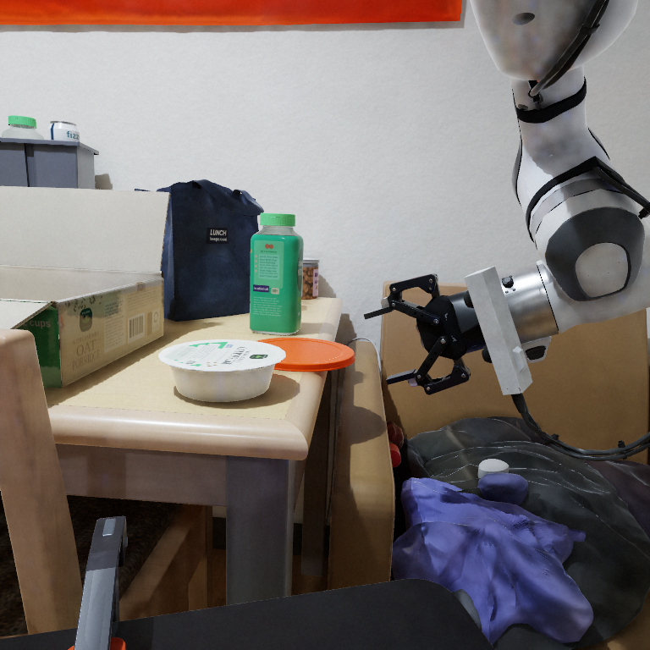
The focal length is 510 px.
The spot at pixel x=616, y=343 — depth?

109.8 centimeters

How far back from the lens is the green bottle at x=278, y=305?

83.4 centimeters

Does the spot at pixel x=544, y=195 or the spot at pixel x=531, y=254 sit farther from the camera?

the spot at pixel x=531, y=254

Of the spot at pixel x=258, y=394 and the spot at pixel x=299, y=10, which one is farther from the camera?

the spot at pixel x=299, y=10

